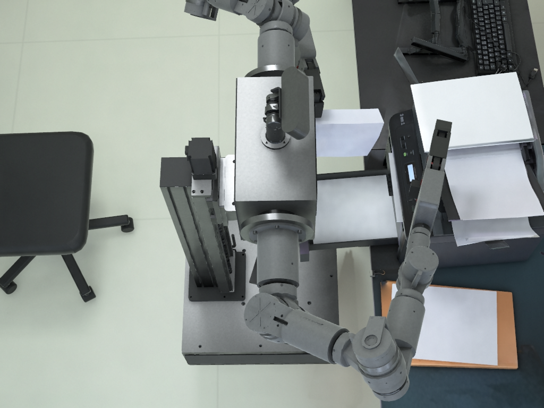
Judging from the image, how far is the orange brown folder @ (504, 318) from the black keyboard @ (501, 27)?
0.99 m
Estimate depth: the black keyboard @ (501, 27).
2.71 m
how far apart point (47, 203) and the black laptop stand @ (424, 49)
1.36 m
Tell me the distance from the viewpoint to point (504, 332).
2.30 m
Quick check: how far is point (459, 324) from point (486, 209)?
0.38 m
